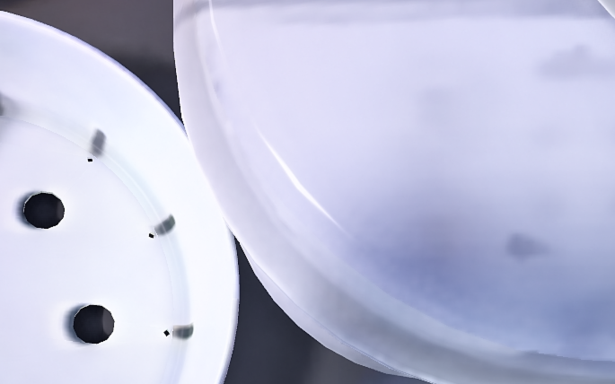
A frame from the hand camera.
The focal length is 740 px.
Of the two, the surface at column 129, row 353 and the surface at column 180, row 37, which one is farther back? surface at column 129, row 353
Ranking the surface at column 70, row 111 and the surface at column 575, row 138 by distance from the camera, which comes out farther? surface at column 70, row 111
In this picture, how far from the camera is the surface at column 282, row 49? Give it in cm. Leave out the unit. 13.0
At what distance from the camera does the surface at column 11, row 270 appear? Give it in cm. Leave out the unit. 28.6
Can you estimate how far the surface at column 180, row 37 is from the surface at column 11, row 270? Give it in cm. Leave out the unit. 18.0
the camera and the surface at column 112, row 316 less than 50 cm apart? yep
